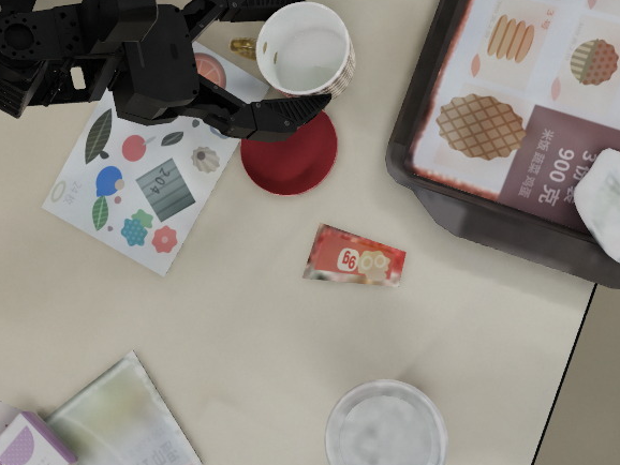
(1) The flat square packet at pixel (128, 454) and the dark gray serving tray at pixel (491, 218): distance (millimeters)? Format: JSON
Solution: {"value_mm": 385}
(2) Distance of the dark gray serving tray at pixel (491, 218) from the lens (millimeters)? Format: JSON
Solution: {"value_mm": 787}
(3) Which object, the spot at pixel (617, 418) or the spot at pixel (155, 30), has more distance to the camera? Format: JSON
Solution: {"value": "spot at pixel (617, 418)"}
(4) Looking at this photo, what's the depth of the flat square packet at pixel (128, 454) (millimeters)? Format: JSON
Solution: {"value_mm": 834}
(5) Estimate, in the real 3D scene, the distance from the white brown patterned mug at pixel (301, 42) to the spot at pixel (157, 437). Report lengths in millimeters. Format: JSON
Solution: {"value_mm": 378}
